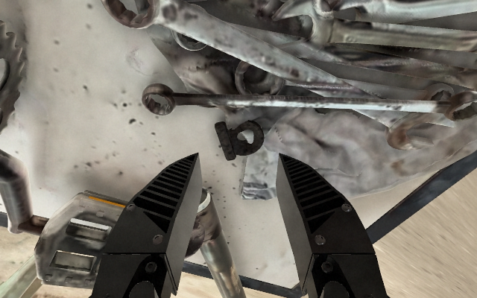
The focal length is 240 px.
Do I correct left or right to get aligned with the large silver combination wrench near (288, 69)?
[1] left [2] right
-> 2
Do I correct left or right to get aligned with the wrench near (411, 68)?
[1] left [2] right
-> 2
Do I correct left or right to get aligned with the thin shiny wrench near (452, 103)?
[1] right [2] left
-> 1
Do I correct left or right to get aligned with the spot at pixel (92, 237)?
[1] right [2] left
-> 2
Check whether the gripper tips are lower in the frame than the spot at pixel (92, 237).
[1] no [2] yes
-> 1
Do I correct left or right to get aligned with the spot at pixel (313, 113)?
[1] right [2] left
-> 1
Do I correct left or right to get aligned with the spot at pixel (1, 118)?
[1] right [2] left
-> 2
